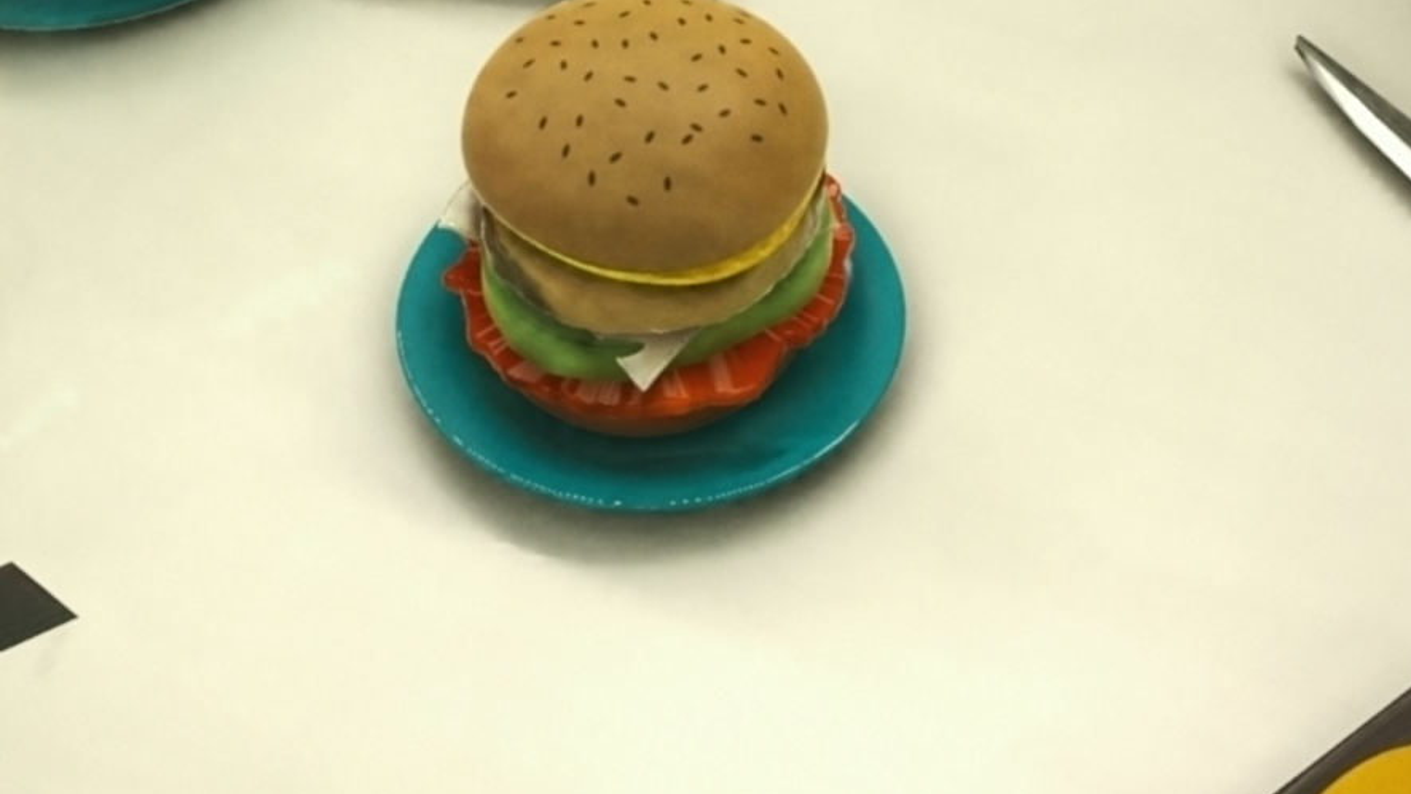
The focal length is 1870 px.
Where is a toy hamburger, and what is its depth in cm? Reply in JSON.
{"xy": [662, 128], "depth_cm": 31.2}
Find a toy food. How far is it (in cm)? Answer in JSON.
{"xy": [718, 375], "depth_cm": 34.2}
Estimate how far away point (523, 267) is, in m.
0.325
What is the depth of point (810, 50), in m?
0.431
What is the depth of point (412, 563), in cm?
34.0
